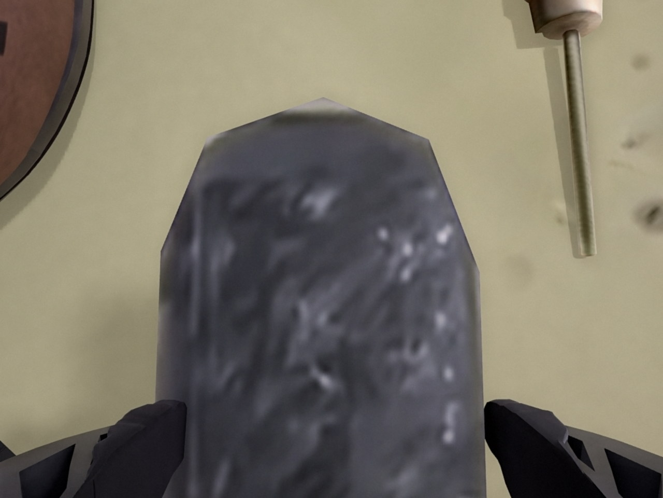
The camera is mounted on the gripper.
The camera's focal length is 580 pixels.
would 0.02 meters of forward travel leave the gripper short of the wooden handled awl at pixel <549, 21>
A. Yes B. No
A

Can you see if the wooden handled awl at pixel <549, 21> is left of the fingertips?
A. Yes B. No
B

